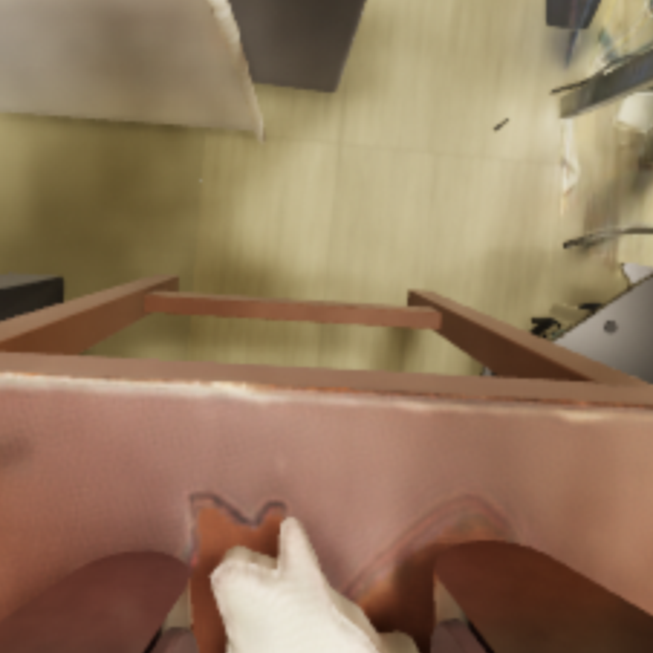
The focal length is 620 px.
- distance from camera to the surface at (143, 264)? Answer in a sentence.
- The surface at (143, 264) appears at a camera distance of 0.833 m.
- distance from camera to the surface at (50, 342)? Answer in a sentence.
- The surface at (50, 342) appears at a camera distance of 0.396 m.
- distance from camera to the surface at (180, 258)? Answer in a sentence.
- The surface at (180, 258) appears at a camera distance of 0.835 m.
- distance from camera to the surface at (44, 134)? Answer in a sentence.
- The surface at (44, 134) appears at a camera distance of 0.796 m.
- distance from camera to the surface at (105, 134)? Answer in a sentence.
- The surface at (105, 134) appears at a camera distance of 0.801 m.
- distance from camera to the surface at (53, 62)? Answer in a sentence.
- The surface at (53, 62) appears at a camera distance of 0.549 m.
